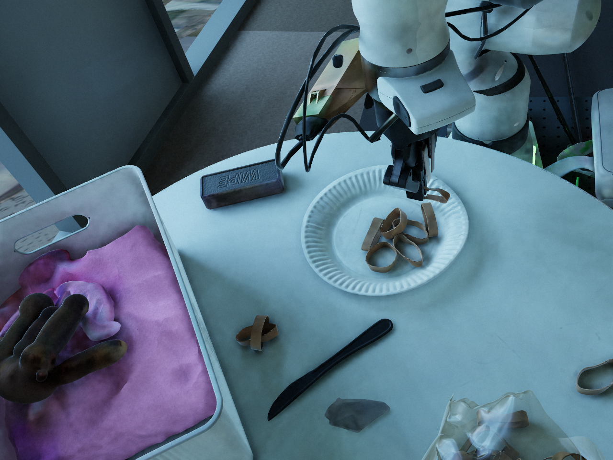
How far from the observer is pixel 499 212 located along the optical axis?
782 mm

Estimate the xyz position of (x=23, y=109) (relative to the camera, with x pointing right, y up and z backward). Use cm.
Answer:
(-100.7, 43.0, -206.3)

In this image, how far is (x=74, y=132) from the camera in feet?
7.561

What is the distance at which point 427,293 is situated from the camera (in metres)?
0.729

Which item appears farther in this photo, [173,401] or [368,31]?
[173,401]

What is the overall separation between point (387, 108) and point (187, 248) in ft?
1.305

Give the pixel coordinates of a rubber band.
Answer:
[394,232]

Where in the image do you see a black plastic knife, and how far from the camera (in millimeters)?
(381, 325), 711 millimeters

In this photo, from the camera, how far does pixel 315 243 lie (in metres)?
0.796

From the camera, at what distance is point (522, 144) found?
913mm

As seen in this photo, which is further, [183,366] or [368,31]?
[183,366]

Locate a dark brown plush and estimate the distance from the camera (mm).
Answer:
(47, 329), 635 mm

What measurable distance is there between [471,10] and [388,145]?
1.032ft

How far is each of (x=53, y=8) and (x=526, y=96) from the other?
1.892 m

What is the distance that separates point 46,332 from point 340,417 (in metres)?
0.337

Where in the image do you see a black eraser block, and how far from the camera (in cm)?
(272, 178), 86.9 cm

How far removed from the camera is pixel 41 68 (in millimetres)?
2113

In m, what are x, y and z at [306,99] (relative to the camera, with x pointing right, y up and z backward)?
(0.000, 0.116, -0.516)

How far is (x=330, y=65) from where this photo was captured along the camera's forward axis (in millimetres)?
651

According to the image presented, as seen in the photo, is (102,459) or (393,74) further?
(102,459)

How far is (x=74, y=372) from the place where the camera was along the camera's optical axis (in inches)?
24.76
